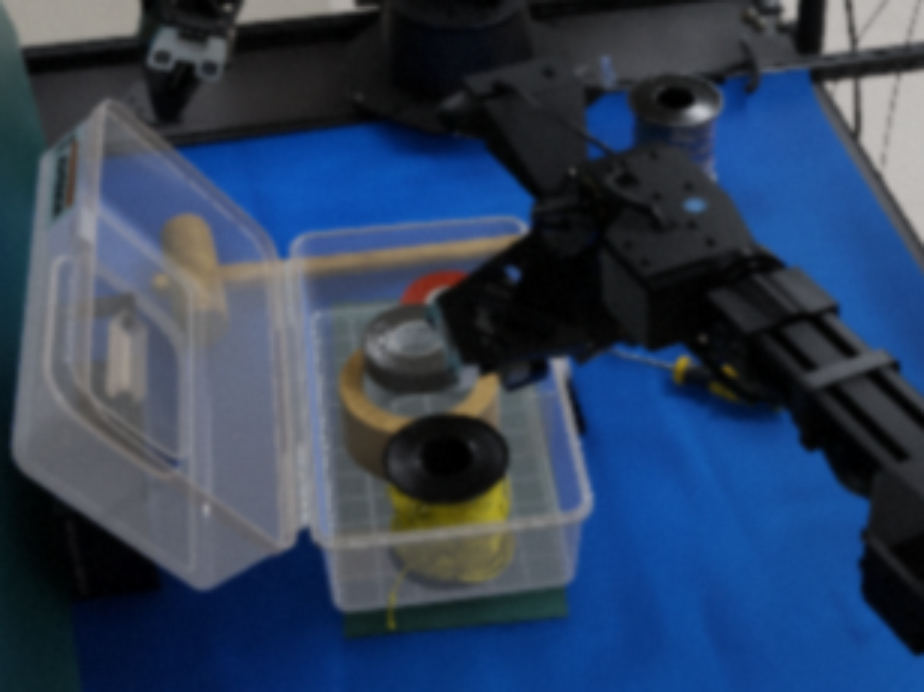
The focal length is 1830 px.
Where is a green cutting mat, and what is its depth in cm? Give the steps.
Pixel: (449, 615)
Endpoints: (343, 628), (565, 601)
Size in pixels = √((565 - 343)² + (628 - 601)²) = 224 px
True size ≈ 14.3 cm
Distance = focal length × true size / size in pixels = 1830 × 14.3 / 224 = 116.8 cm
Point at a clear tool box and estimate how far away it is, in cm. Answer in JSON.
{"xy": [209, 404], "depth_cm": 127.3}
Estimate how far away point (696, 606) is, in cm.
120.6
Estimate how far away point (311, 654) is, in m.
1.158
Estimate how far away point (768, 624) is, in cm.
119.8
